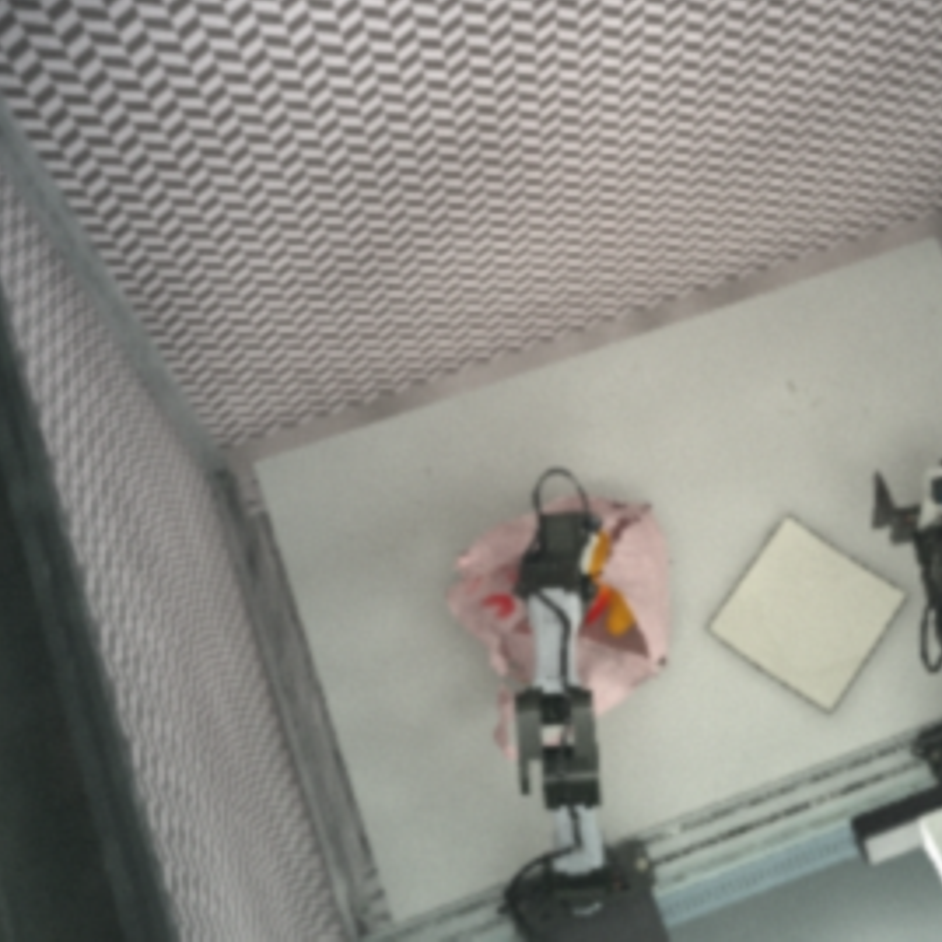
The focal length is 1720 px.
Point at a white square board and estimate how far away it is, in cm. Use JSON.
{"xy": [803, 586], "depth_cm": 248.5}
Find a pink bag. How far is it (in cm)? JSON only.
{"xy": [642, 649], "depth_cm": 245.3}
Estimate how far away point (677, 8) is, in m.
1.91
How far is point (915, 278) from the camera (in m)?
2.67
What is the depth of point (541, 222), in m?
2.27
